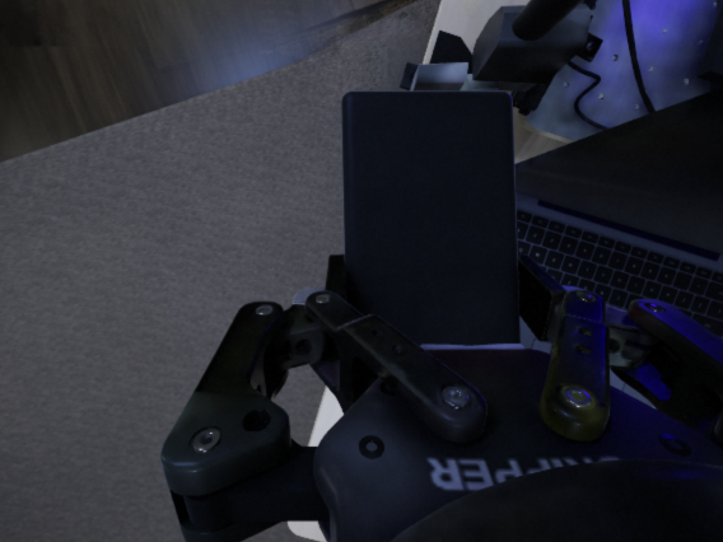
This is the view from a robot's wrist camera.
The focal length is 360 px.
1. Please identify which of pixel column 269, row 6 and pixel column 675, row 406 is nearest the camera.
pixel column 675, row 406
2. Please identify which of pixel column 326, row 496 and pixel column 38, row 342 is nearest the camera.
pixel column 326, row 496
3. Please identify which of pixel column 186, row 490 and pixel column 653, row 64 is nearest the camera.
pixel column 186, row 490
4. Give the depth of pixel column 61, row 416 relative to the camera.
1.198 m
